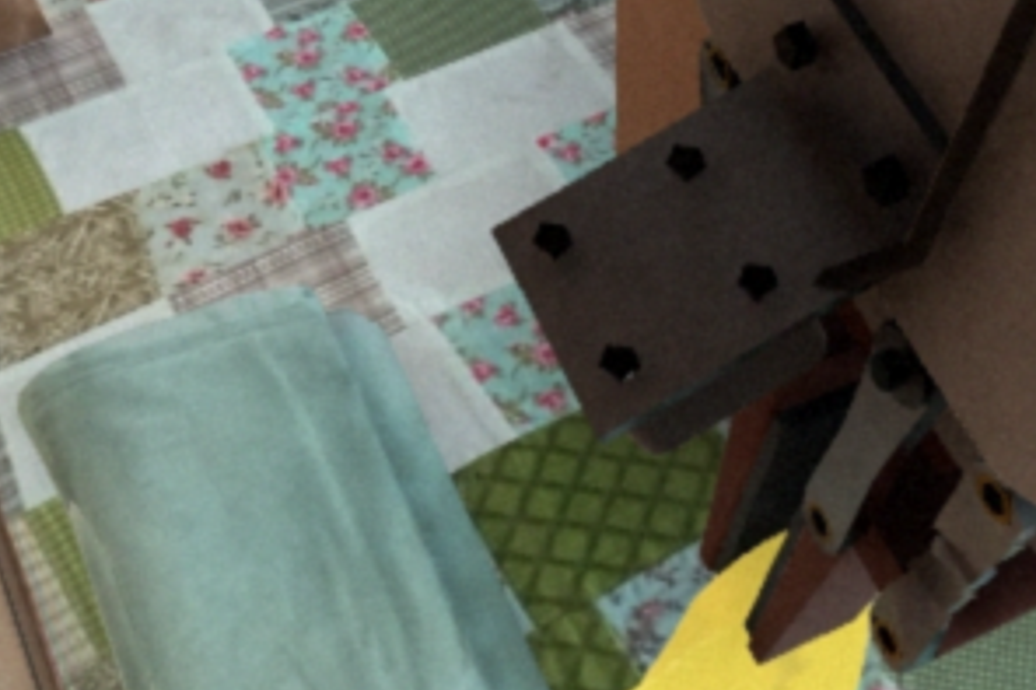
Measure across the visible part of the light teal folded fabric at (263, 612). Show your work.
Real span ≈ 13.5 cm
Edge pixels: (116, 659), (482, 543)
Span in the image = √((482 − 116)² + (659 − 543)²) = 384 px
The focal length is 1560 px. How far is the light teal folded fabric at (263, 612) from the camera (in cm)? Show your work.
Depth = focal length × real span ÷ span in the image = 1560 × 13.5 ÷ 384 = 54.8 cm
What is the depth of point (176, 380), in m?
0.612
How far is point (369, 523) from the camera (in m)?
0.563
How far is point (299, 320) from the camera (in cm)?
63.9
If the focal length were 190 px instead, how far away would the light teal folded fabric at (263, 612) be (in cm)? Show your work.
Depth = focal length × real span ÷ span in the image = 190 × 13.5 ÷ 384 = 6.7 cm
